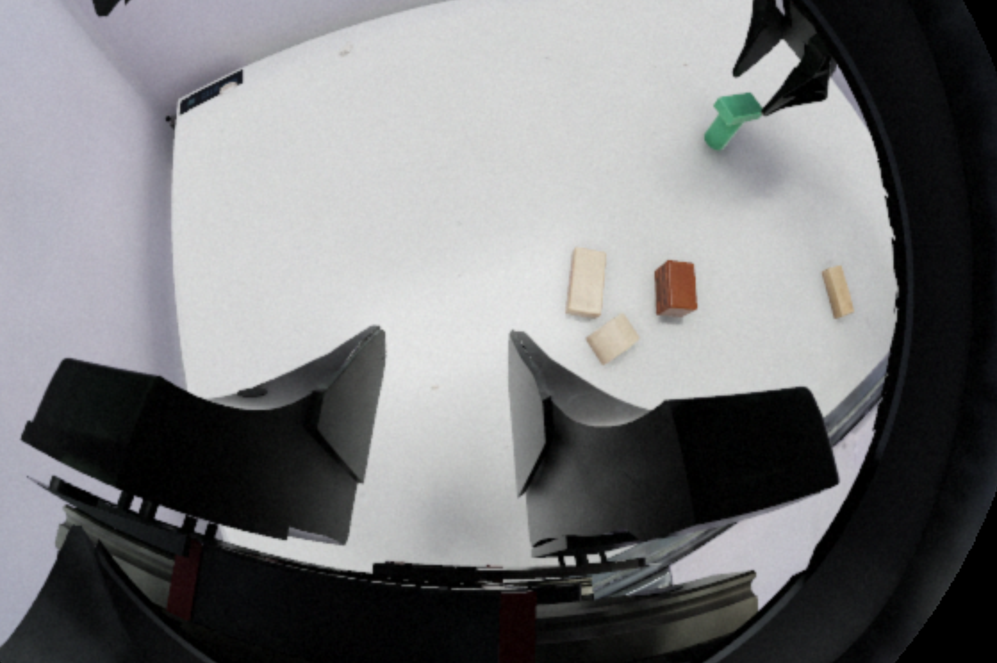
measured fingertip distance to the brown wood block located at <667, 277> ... 273 mm
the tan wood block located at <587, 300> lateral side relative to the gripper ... right
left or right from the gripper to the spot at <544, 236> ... right
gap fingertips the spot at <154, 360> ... 396 mm
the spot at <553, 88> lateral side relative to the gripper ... right
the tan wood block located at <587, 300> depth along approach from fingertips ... 134 mm
